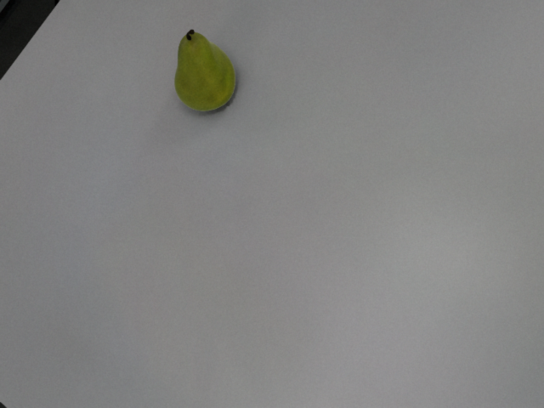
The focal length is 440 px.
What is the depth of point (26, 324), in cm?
51.3
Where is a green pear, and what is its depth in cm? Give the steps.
Location: (206, 76)
Endpoints: (201, 111), (209, 40)
Apparent span = sqrt((209 - 201)^2 + (111 - 40)^2) = 71 px
Real span: about 7.9 cm
Depth = focal length * real span / apparent span = 440 * 7.9 / 71 = 49.0 cm
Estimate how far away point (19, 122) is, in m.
0.579
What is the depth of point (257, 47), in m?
0.546
